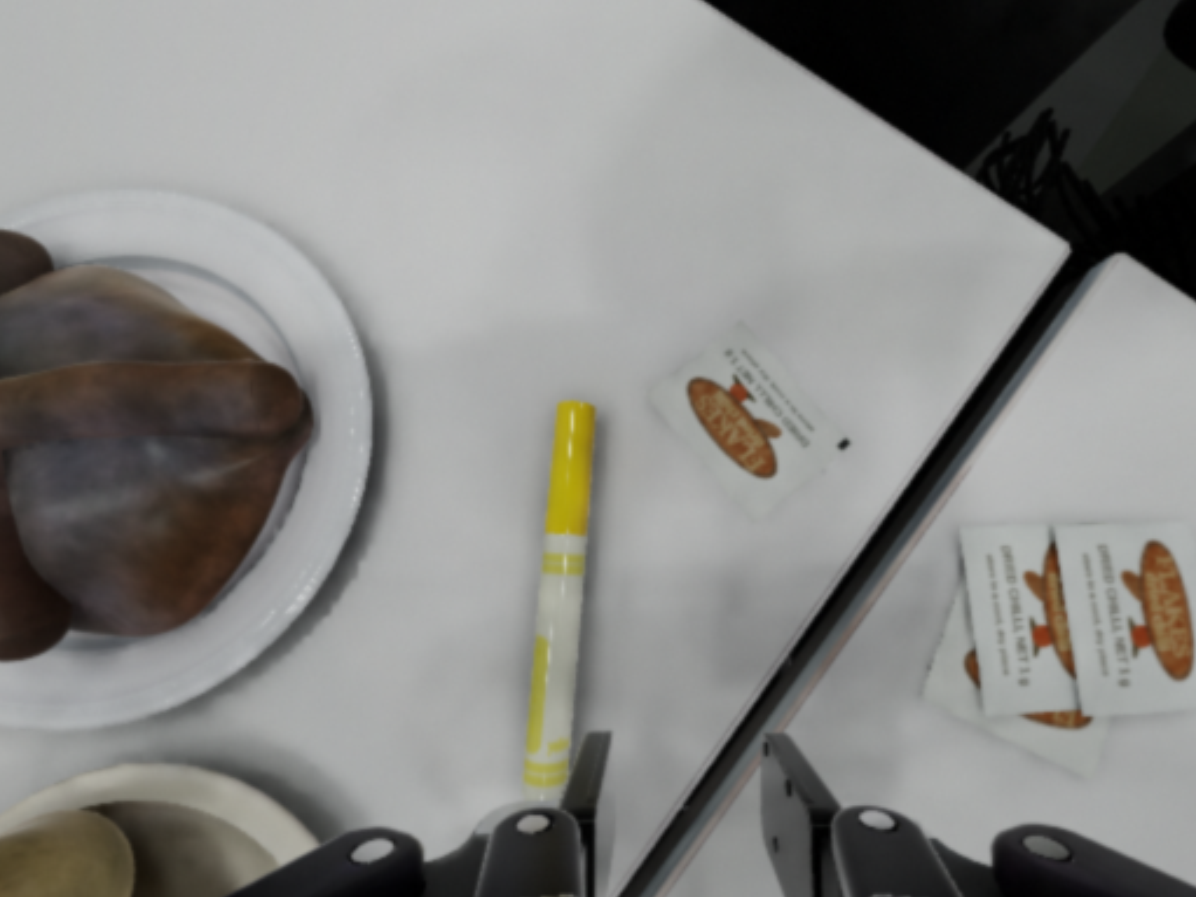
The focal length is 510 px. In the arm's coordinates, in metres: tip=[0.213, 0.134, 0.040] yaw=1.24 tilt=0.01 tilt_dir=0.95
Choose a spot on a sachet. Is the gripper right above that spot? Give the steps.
Sachet: pixel (1007, 560)
Where the gripper would land: (673, 693)
Offset right in the picture ≈ 0.118 m
Offset up in the picture ≈ 0.046 m
Picture right, in the arm's axes = (cos(yaw), sin(yaw)) = (cos(1.24), sin(1.24)) = (0.325, 0.946)
Picture up, in the arm's axes = (-sin(yaw), cos(yaw)) = (-0.946, 0.325)
Move = offset right · picture right + offset up · picture up = 0.118 · (0.325, 0.946) + 0.046 · (-0.946, 0.325) = (-0.005, 0.127) m
New position = tip + move = (0.213, 0.134) + (-0.005, 0.127) = (0.208, 0.261) m
Length of the move = √((-0.005)² + 0.127²) = 0.127 m
Lined up (within 0.02 m)? 0.127 ≥ 0.02, so no
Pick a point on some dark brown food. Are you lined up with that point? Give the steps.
Dark brown food: pixel (83, 434)
Where the gripper would land: (673, 693)
Offset right in the picture ≈ -0.172 m
Offset up in the picture ≈ 0.084 m
Picture right, in the arm's axes = (cos(yaw), sin(yaw)) = (cos(1.24), sin(1.24)) = (0.325, 0.946)
Picture up, in the arm's axes = (-sin(yaw), cos(yaw)) = (-0.946, 0.325)
Move = offset right · picture right + offset up · picture up = -0.172 · (0.325, 0.946) + 0.084 · (-0.946, 0.325) = (-0.135, -0.135) m
New position = tip + move = (0.213, 0.134) + (-0.135, -0.135) = (0.078, -0.001) m
Length of the move = √((-0.135)² + (-0.135)²) = 0.191 m
Lined up (within 0.02 m)? 0.191 ≥ 0.02, so no
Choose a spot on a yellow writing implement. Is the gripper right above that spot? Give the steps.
Yellow writing implement: pixel (546, 696)
Where the gripper would land: (673, 693)
Offset right in the picture ≈ -0.041 m
Offset up in the picture ≈ 0.004 m
Picture right, in the arm's axes = (cos(yaw), sin(yaw)) = (cos(1.24), sin(1.24)) = (0.325, 0.946)
Picture up, in the arm's axes = (-sin(yaw), cos(yaw)) = (-0.946, 0.325)
Move = offset right · picture right + offset up · picture up = -0.041 · (0.325, 0.946) + 0.004 · (-0.946, 0.325) = (-0.017, -0.037) m
New position = tip + move = (0.213, 0.134) + (-0.017, -0.037) = (0.196, 0.097) m
Length of the move = √((-0.017)² + (-0.037)²) = 0.041 m
Lined up (within 0.02 m)? 0.041 ≥ 0.02, so no
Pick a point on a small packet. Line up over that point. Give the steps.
Small packet: pixel (1152, 612)
Where the gripper would land: (673, 693)
Offset right in the picture ≈ 0.165 m
Offset up in the picture ≈ 0.028 m
Picture right, in the arm's axes = (cos(yaw), sin(yaw)) = (cos(1.24), sin(1.24)) = (0.325, 0.946)
Picture up, in the arm's axes = (-sin(yaw), cos(yaw)) = (-0.946, 0.325)
Move = offset right · picture right + offset up · picture up = 0.165 · (0.325, 0.946) + 0.028 · (-0.946, 0.325) = (0.027, 0.165) m
New position = tip + move = (0.213, 0.134) + (0.027, 0.165) = (0.240, 0.299) m
Length of the move = √(0.027² + 0.165²) = 0.167 m
Lined up to begin with (within 0.02 m)? 0.167 ≥ 0.02, so no
